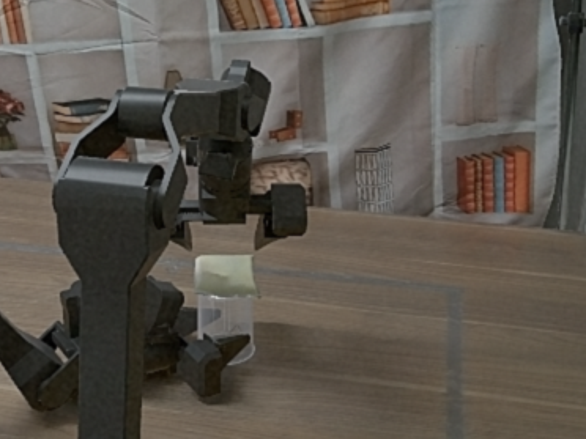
### Estimate depth: the cream sponge @ x=229, y=272. [feet]
Approximately 3.6 feet.

### Range to the point at x=303, y=417? [feet]
Approximately 3.3 feet.

### Would you say the point at x=443, y=258 is behind the point at x=170, y=306, depth-wise, from the camera's view? Answer yes or no.
Yes.

### Checking: how far is the point at x=473, y=357 from my camera right now? [feet]
Approximately 3.7 feet.

### Between the cream sponge @ x=229, y=272 and the point at x=270, y=260, how far is it? [feet]
Approximately 0.9 feet.

### how far away is the point at x=25, y=18 from the camera in this shot
[feet]
Approximately 5.0 feet.

### Estimate the distance from the camera to the point at x=270, y=260. [feet]
Approximately 4.5 feet.

